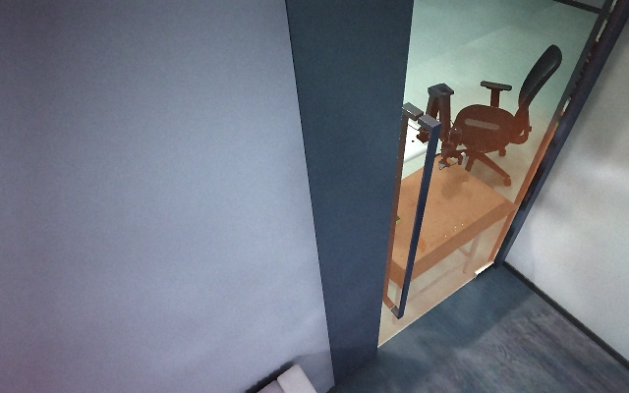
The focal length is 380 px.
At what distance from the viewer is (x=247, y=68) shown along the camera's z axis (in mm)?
675

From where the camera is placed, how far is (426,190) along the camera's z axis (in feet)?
4.124

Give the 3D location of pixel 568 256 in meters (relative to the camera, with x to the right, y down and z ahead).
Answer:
(1.381, 0.328, 2.081)

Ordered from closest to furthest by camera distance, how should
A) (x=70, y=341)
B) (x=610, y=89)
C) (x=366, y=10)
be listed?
1. (x=366, y=10)
2. (x=70, y=341)
3. (x=610, y=89)

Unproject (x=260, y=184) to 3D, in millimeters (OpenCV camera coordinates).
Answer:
(-121, -28, 866)

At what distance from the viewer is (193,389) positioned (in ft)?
4.146

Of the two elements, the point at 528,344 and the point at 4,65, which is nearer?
the point at 4,65

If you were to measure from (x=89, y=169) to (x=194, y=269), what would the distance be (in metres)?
0.369

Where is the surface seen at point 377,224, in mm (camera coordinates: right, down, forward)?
(211, 93, 1275)

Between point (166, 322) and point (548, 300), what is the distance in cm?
228.5

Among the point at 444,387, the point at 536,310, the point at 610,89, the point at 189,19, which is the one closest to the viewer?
the point at 189,19

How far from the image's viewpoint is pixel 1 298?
2.231ft

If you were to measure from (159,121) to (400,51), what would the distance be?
0.535 metres

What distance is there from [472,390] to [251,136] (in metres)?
1.999

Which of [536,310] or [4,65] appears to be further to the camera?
[536,310]

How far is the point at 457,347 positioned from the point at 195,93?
2.156 meters

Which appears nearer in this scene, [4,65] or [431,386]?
[4,65]

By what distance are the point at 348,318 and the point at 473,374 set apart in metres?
0.994

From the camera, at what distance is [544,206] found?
2065mm

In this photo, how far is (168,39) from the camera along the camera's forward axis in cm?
57.6

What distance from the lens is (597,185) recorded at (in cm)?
176.3

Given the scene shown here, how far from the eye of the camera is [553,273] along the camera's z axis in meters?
2.223

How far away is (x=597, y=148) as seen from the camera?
66.45 inches
